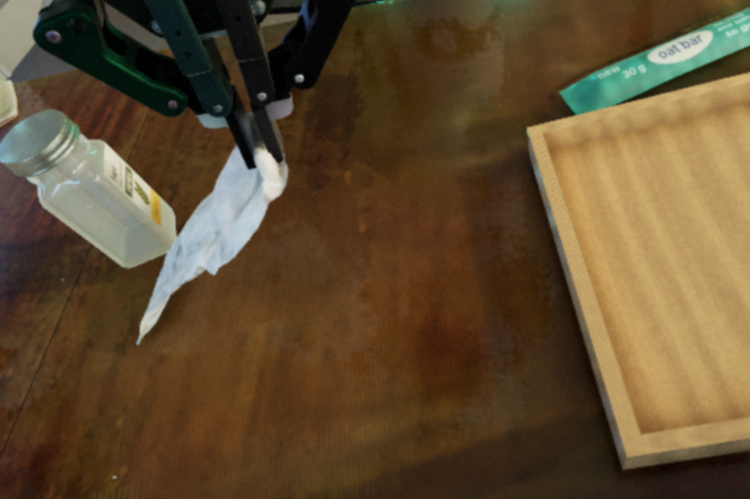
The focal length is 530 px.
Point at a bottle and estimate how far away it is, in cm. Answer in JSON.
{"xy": [108, 184], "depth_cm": 32.8}
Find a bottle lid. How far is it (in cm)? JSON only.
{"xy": [25, 141], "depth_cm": 30.5}
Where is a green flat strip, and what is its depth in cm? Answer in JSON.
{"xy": [598, 95], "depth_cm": 35.4}
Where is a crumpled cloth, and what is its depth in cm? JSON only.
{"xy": [233, 210], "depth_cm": 29.1}
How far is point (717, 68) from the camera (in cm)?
35.3
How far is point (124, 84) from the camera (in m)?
0.223
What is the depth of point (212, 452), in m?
0.293
